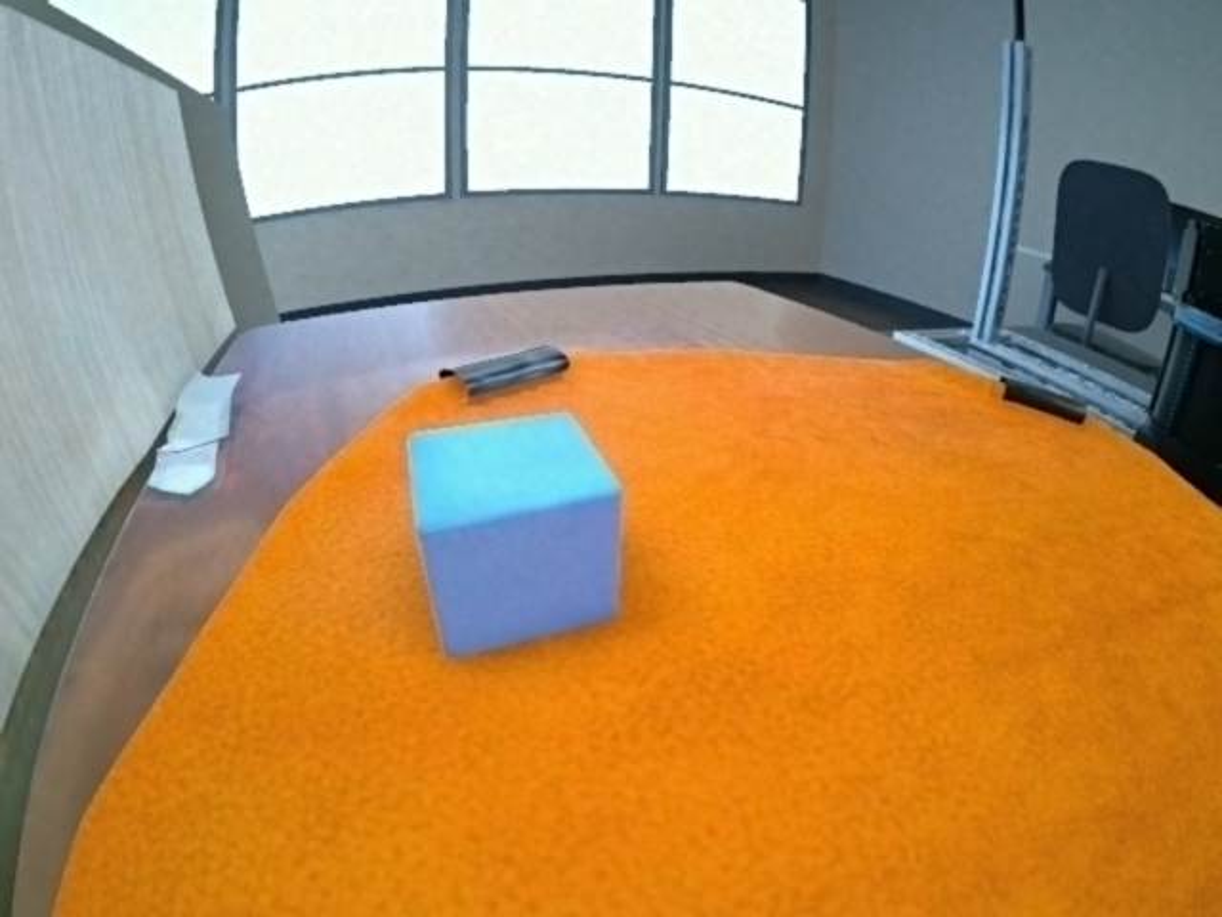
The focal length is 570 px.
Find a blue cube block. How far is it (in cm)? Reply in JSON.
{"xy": [545, 480], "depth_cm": 8.1}
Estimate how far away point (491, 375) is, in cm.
17.3
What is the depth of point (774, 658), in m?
0.085
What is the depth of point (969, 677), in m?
0.077
